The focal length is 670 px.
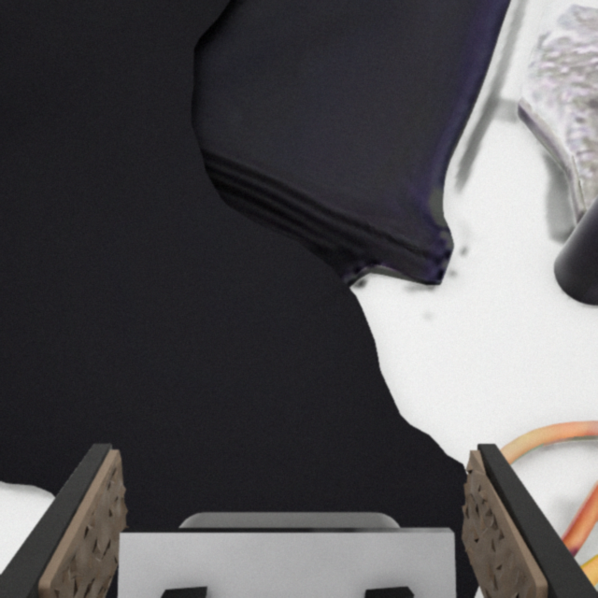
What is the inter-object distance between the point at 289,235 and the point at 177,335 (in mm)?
83

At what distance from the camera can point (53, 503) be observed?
13.1 cm

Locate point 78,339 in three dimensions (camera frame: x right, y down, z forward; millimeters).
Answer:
(-109, 20, 331)

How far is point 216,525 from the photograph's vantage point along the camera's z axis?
0.064 metres

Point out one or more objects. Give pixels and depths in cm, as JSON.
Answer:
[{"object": "orange handled scissors", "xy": [521, 449], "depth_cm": 31.2}]

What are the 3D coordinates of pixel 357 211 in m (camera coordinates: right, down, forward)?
(0.032, -0.048, 0.369)

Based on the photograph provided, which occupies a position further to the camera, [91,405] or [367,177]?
[367,177]

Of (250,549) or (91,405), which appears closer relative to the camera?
(250,549)

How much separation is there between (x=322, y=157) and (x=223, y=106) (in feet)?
0.233

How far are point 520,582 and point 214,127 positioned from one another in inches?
12.95

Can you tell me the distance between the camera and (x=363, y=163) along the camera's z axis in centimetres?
38.4

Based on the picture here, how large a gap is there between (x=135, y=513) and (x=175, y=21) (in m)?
0.299

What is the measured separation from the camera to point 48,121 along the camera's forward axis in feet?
1.297

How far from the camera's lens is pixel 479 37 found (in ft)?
1.486

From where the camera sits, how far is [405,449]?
310 mm

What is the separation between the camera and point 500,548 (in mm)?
128

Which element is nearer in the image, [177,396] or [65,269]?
[177,396]

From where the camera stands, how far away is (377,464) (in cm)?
30.4
